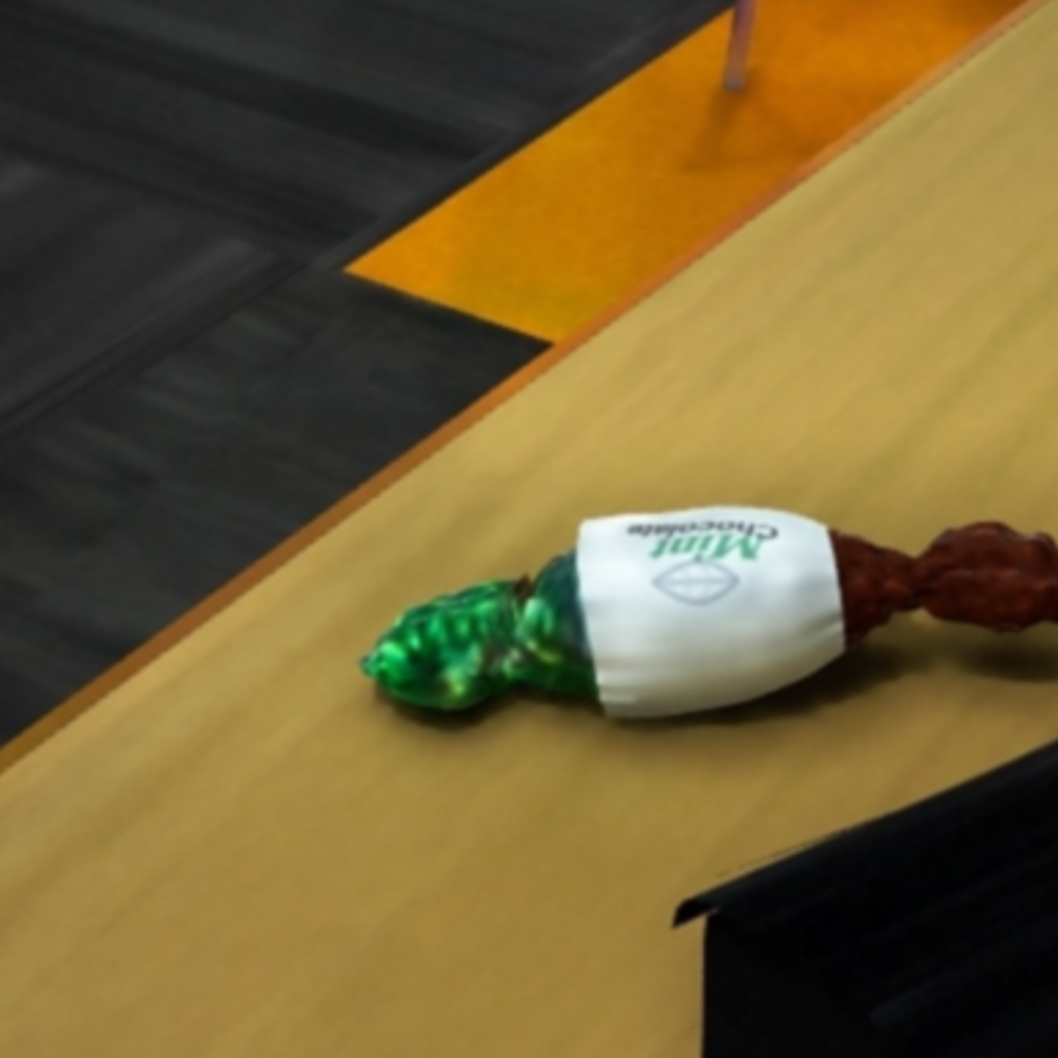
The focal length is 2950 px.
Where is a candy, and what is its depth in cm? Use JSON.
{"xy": [784, 578], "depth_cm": 24.1}
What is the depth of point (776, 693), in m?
0.249
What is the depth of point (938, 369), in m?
0.290
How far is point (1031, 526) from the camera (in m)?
0.267
